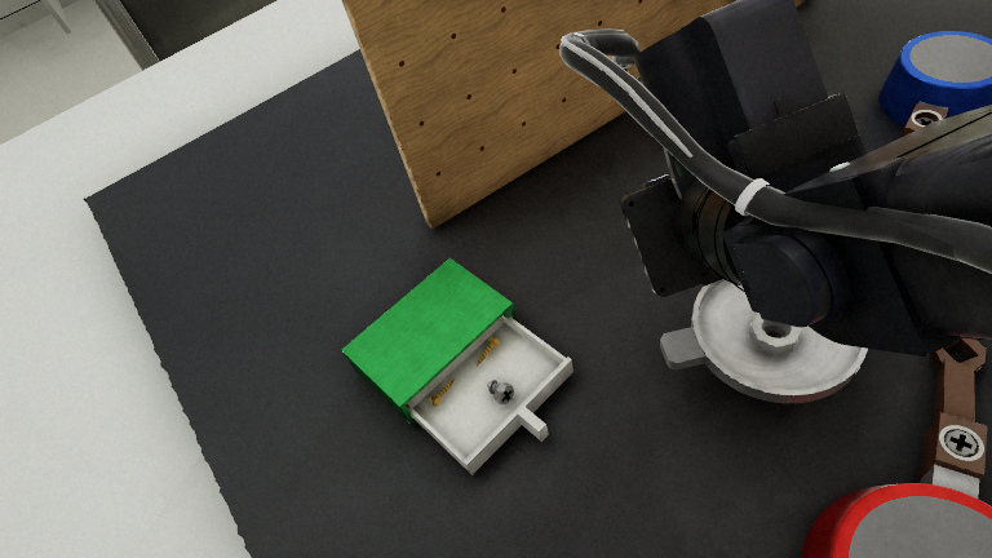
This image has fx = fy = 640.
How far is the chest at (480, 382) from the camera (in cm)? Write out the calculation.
Actual span ~ 16.7 cm
Opposite edges: (397, 301), (538, 439)
Span in the image = sqrt((538 - 397)**2 + (439 - 301)**2) = 197 px
Depth = focal length * actual span / span in the image = 640 * 16.7 / 197 = 54.3 cm
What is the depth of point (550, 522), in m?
0.454
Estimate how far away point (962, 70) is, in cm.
58.5
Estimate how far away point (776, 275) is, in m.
0.220
